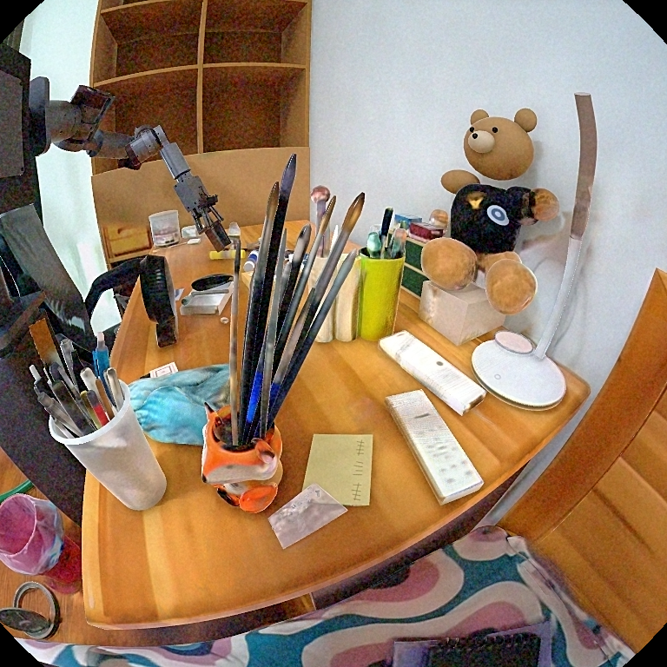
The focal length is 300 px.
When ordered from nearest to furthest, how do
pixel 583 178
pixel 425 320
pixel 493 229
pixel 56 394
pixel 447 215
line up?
pixel 56 394
pixel 583 178
pixel 493 229
pixel 425 320
pixel 447 215

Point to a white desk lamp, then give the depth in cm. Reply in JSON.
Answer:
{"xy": [535, 392], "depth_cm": 31.9}

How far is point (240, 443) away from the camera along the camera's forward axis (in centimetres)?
22.8

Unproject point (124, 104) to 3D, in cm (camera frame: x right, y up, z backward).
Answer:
(-99.3, 108.8, -90.8)

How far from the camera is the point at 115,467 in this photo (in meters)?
0.165

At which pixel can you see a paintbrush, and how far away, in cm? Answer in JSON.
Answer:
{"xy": [265, 241], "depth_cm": 17.2}

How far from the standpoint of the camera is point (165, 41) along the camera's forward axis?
0.809 meters

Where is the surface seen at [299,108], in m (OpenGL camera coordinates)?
(-0.147, 0.962, -1.052)

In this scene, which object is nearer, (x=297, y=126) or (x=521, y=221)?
(x=521, y=221)

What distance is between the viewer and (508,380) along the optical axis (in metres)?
0.340

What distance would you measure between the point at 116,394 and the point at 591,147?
50.0 centimetres

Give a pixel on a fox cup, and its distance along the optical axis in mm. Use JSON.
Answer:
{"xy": [260, 472], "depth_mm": 192}

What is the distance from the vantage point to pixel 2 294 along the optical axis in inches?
9.77

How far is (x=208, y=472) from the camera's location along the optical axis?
0.620ft

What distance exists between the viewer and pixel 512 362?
37.1 centimetres

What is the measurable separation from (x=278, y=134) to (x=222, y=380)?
148.7cm

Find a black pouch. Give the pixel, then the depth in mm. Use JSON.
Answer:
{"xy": [214, 278], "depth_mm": 552}

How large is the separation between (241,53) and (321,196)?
1.454 metres

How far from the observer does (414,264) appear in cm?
55.6

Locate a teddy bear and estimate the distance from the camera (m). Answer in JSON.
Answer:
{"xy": [511, 292], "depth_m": 0.354}

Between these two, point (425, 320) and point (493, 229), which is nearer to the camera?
point (493, 229)

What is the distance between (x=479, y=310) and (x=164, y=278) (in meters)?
0.463
